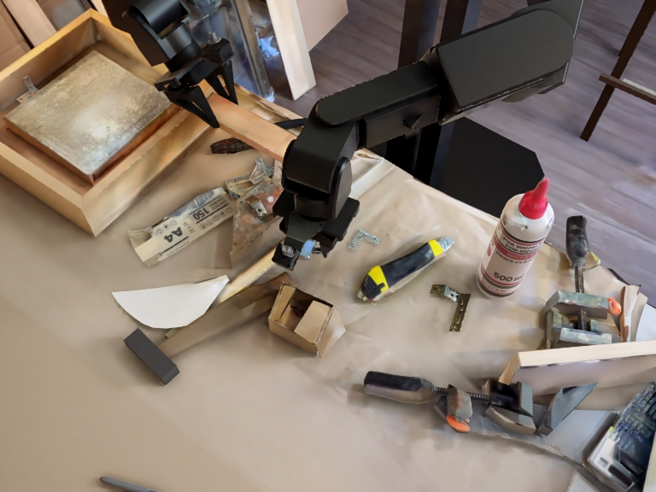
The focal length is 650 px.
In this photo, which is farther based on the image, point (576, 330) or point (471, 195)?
point (471, 195)

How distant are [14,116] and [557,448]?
0.95 meters

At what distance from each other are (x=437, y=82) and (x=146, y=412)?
560 millimetres

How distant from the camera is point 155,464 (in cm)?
81.5

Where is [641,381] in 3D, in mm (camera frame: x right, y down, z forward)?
(419, 181, 869)

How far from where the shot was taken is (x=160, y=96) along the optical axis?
1.09 metres

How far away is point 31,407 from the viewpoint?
853 mm

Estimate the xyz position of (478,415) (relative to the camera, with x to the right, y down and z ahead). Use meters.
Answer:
(0.193, 0.217, 0.835)

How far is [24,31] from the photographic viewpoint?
67.70 inches

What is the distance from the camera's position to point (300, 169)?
773 mm

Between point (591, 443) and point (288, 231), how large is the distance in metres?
0.47

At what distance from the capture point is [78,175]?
102.6 cm

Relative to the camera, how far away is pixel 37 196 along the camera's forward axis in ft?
3.36

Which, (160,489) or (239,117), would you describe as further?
(239,117)

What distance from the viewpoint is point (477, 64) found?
2.513 feet

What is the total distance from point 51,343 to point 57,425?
4.68 inches

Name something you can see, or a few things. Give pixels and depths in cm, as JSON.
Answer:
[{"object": "flat white pointed scrap", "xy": [177, 301], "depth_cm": 92.6}, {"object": "brown wooden handle", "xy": [248, 298], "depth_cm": 91.4}, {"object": "small brown cardboard box", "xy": [319, 335], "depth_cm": 86.7}, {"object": "clamp", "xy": [497, 416], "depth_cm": 81.0}, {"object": "printed beige paper strip", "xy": [213, 207], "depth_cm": 101.8}]
